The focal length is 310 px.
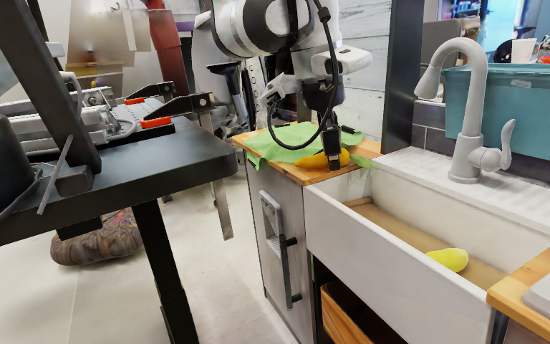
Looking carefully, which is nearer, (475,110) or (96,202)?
(96,202)

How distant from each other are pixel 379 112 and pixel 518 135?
0.917 feet

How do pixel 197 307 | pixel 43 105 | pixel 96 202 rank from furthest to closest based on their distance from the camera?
pixel 197 307, pixel 96 202, pixel 43 105

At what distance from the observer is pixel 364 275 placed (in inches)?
18.84

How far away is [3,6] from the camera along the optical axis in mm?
184

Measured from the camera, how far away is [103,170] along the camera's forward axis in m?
0.316

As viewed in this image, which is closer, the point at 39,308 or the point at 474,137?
the point at 474,137

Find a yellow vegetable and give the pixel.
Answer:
(306, 163)

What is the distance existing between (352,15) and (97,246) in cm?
126.3

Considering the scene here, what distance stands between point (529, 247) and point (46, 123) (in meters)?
0.558

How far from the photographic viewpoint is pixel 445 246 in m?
0.512

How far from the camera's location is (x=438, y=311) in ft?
1.185

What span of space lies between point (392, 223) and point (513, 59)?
4.035 ft

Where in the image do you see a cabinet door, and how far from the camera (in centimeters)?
(280, 239), 66.3 centimeters

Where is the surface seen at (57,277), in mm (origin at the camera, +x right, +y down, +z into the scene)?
(-913, 444, 1302)

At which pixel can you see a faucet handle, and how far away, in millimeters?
(497,158), 452 millimeters

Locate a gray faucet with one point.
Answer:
(478,88)

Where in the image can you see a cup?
(520, 48)

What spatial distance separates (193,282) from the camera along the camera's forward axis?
118.9cm

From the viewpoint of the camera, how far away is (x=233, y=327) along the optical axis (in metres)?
0.979

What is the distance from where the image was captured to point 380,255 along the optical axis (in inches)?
16.92

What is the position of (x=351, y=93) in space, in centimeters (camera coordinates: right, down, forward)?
(18.9, -19.3, 76.3)
